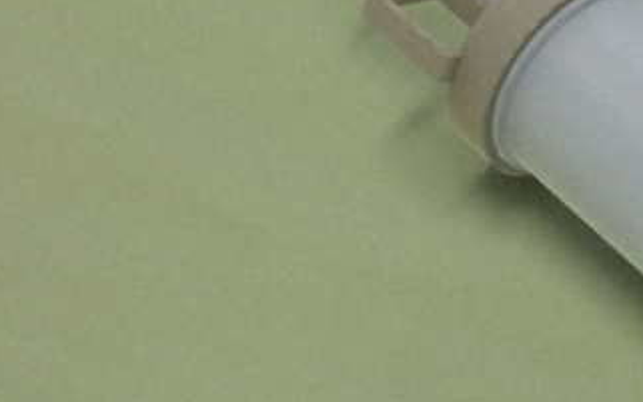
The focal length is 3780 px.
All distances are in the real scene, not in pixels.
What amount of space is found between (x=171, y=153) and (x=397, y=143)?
4.7 cm

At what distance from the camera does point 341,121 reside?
790 mm

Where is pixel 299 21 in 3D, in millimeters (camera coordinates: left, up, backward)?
(5, 39, -811)

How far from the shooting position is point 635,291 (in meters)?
0.753

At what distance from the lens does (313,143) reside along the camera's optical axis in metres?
0.787

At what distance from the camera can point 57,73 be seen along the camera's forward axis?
80.7cm

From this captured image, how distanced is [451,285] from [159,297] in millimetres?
59

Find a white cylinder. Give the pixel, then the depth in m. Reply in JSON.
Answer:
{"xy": [625, 113], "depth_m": 0.726}

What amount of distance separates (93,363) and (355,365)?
5.2cm

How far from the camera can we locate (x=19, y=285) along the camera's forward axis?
76.7 cm

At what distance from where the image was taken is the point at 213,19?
814 mm

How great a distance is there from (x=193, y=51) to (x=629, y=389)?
0.133 m

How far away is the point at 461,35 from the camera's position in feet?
2.640

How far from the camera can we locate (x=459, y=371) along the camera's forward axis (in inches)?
29.23

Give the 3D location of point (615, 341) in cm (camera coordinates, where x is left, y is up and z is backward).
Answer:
(-5.8, -2.8, -74.4)
